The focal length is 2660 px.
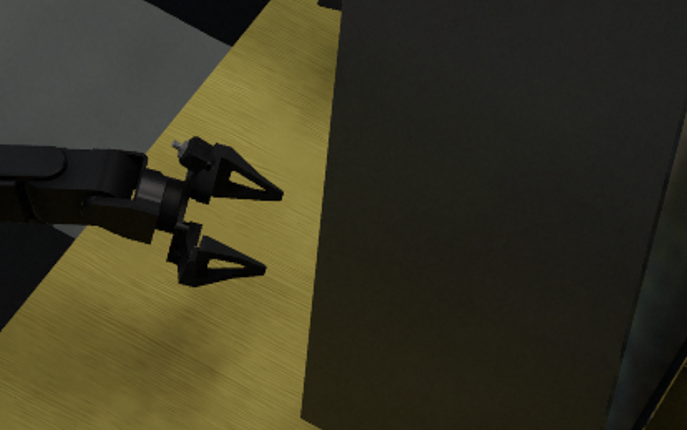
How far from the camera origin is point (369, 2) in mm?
2312

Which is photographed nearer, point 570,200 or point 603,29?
point 603,29

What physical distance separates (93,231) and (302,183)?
10.19 inches

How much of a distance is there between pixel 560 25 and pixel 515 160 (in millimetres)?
185

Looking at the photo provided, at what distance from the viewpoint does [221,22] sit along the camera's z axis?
168.82 inches

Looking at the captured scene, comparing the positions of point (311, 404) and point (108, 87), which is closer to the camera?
point (311, 404)

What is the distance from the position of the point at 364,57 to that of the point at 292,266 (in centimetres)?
76.6

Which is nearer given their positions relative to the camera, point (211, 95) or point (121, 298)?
point (121, 298)

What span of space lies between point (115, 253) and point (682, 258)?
76.2cm

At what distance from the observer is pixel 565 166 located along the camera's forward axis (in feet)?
7.627

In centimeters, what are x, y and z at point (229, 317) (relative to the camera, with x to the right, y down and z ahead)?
(-13.0, 11.8, 304.7)

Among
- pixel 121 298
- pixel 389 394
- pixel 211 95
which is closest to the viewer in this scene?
pixel 389 394

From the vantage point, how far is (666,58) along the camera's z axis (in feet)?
7.111

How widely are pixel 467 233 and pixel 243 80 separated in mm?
869

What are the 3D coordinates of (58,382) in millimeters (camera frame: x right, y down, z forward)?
(-318, 187, 2974)

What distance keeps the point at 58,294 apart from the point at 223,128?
31.8 centimetres

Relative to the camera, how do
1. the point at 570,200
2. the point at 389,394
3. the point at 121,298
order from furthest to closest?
the point at 121,298 → the point at 389,394 → the point at 570,200

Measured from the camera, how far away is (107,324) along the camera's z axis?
119.26 inches

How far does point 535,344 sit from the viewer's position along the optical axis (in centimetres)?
252.3

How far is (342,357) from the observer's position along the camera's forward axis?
2.705m

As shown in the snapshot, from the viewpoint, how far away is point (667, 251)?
2522mm

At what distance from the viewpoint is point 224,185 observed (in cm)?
282.6

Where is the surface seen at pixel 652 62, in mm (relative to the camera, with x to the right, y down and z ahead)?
(253, -125, 2178)
